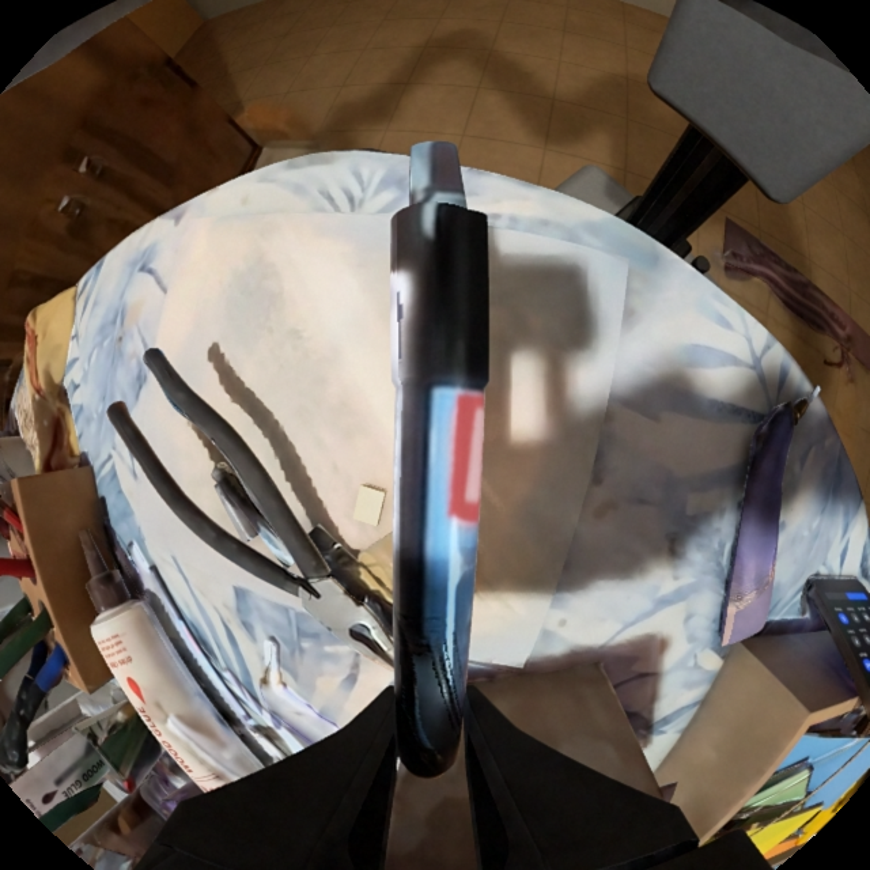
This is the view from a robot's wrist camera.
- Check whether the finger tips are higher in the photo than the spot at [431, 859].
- Yes.
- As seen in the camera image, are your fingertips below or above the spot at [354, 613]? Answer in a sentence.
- The fingertips appear below the spot at [354, 613] in the camera image.
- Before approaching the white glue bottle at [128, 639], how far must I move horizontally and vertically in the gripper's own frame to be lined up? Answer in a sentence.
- The in-plane displacement from the gripper axis to the white glue bottle at [128, 639] amounts to 0.214m to the left and 0.069m down.
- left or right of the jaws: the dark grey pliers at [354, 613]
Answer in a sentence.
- Relative to the end effector, the dark grey pliers at [354, 613] falls on the left.
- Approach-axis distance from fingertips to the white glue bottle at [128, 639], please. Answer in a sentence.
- The remaining forward travel before the fingers are even with the white glue bottle at [128, 639] is 0.085m.
